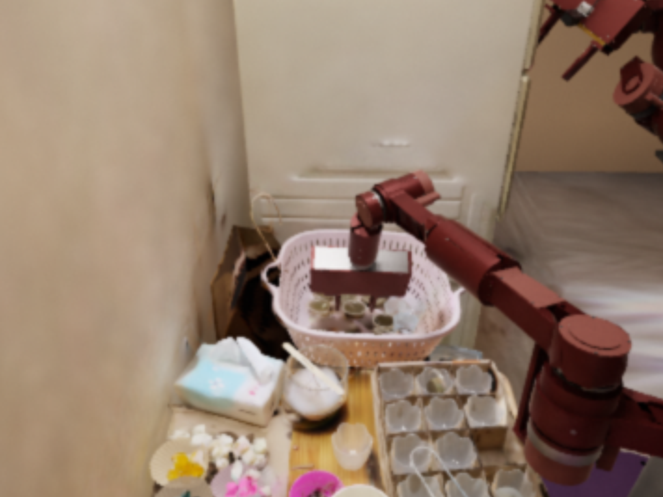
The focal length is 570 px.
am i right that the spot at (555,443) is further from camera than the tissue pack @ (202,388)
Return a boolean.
False
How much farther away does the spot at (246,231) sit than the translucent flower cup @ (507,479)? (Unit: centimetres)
38.6cm
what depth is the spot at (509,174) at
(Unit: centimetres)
107.2cm
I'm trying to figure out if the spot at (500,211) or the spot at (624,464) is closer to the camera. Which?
The spot at (500,211)
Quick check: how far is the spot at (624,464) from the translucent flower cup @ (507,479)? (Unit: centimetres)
82.7cm
